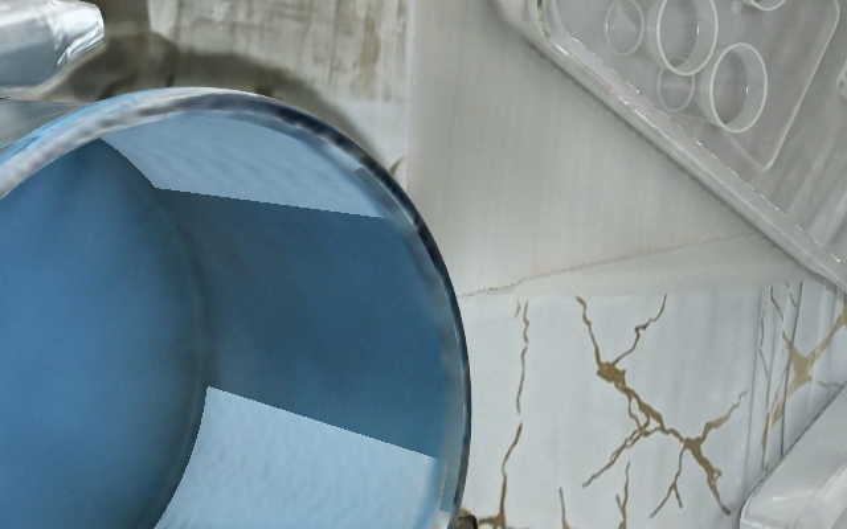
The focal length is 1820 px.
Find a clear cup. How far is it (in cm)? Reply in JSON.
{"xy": [733, 93], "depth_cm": 97.9}
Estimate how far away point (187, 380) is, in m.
0.791
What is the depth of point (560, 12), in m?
0.920
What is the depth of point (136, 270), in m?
0.767
